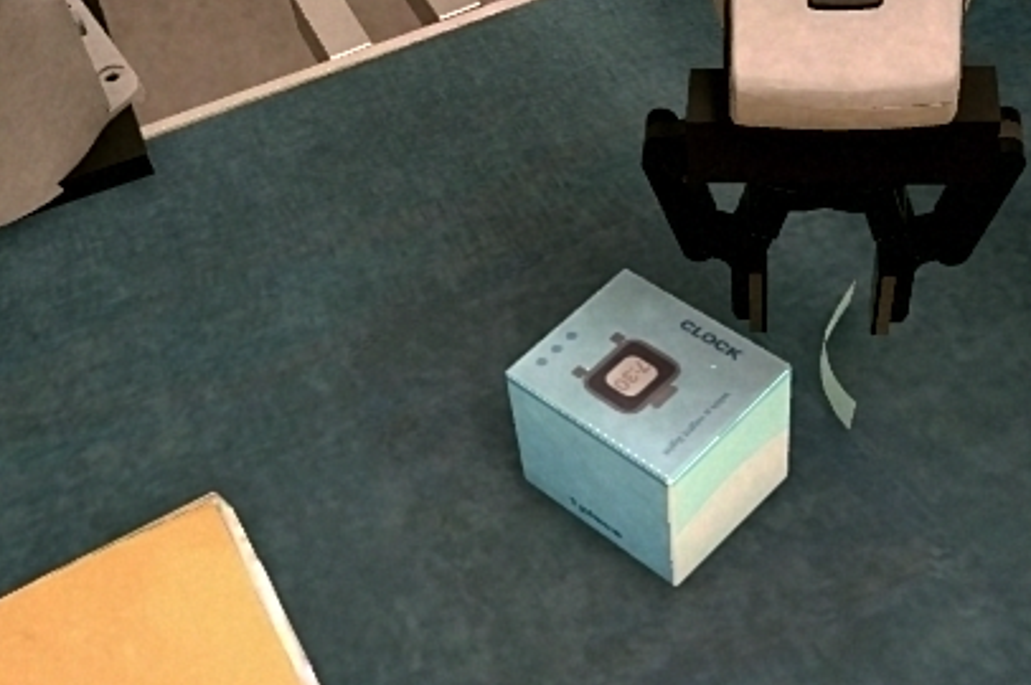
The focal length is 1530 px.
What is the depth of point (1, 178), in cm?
76.5
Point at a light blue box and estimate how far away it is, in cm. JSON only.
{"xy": [664, 480], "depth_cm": 54.0}
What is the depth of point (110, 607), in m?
0.614
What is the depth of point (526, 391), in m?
0.578
